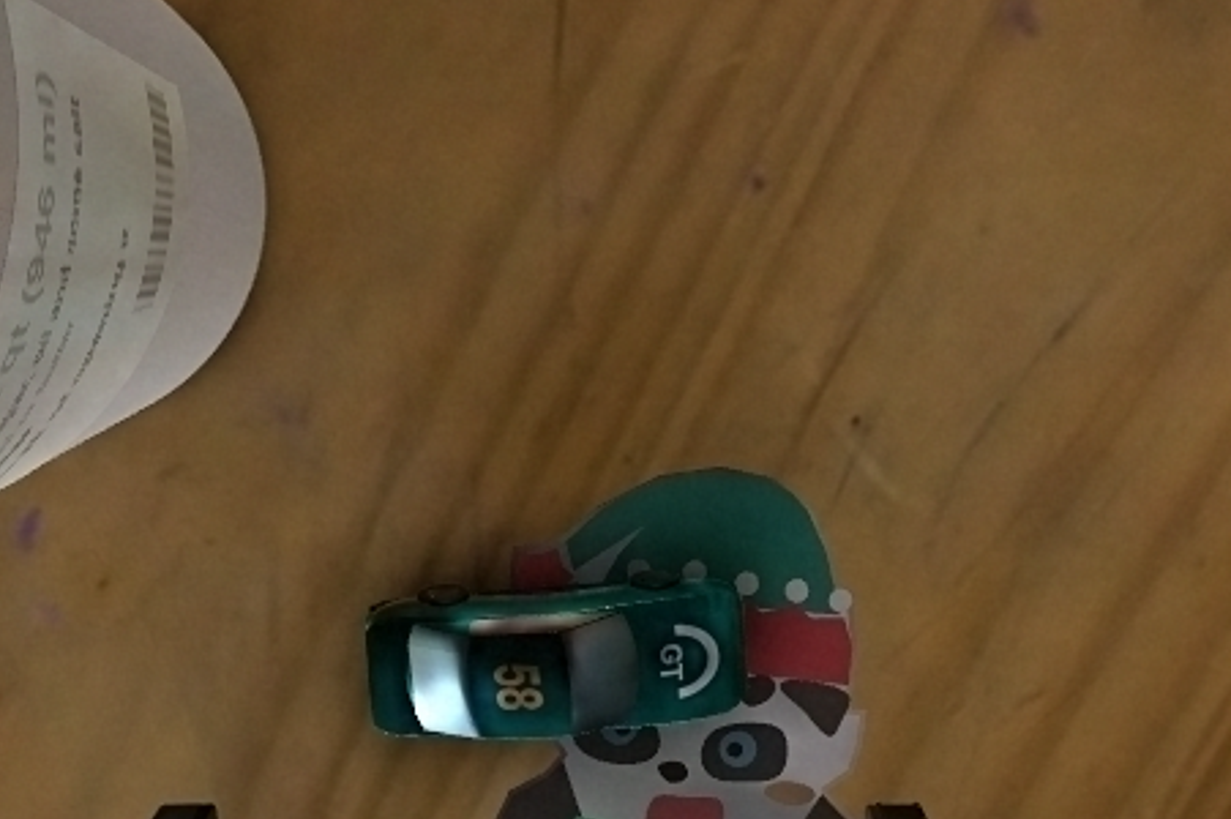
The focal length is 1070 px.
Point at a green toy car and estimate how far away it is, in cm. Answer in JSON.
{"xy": [571, 667], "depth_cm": 18.6}
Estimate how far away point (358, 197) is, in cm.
19.8
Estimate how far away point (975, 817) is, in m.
0.210
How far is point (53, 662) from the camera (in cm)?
20.6
